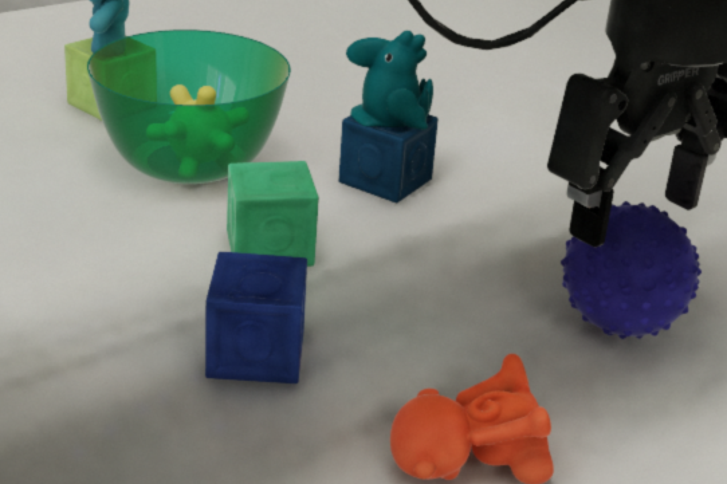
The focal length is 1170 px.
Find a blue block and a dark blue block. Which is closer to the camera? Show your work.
Blue block: at (275, 302), depth ≈ 65.2 cm
Dark blue block: at (399, 176), depth ≈ 87.0 cm
Comparison: 65.2 < 87.0
Answer: blue block
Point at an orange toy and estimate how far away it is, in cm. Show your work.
Location: (507, 420)
Edge pixels: (402, 469), (546, 410)
Span in the image = √((546 − 402)² + (469 − 410)²) = 156 px
Real span ≈ 8.0 cm
Distance = focal length × real span / span in the image = 1170 × 8.0 / 156 = 60.0 cm
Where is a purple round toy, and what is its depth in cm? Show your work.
Location: (645, 267)
Edge pixels: (582, 314), (686, 229)
Span in the image = √((686 − 582)² + (314 − 229)²) = 134 px
Real span ≈ 8.3 cm
Distance = focal length × real span / span in the image = 1170 × 8.3 / 134 = 72.5 cm
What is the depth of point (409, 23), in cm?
125.3
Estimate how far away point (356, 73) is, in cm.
111.4
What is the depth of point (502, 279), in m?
0.796
